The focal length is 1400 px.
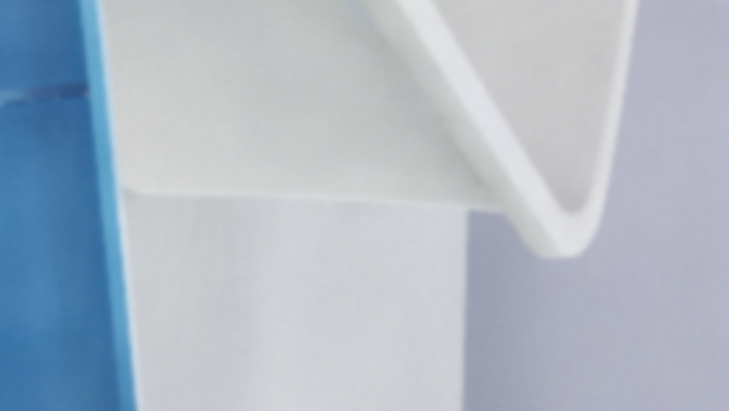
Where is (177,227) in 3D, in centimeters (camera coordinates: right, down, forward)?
(-7.8, 0.9, 57.7)

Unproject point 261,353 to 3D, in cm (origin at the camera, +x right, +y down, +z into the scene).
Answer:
(-4.7, 6.8, 63.6)

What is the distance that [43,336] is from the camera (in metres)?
0.171

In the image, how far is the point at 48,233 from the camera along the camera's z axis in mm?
170

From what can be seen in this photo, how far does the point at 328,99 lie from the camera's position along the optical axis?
427 millimetres

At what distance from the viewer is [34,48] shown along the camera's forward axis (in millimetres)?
169

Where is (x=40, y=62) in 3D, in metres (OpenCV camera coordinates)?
(-0.039, -0.017, 0.169)

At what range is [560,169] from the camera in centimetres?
49.8

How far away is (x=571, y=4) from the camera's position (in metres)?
0.536

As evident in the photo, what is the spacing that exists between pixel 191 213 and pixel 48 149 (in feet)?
1.374

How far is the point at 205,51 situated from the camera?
0.420m

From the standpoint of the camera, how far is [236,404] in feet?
2.019

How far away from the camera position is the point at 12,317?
17.0 centimetres
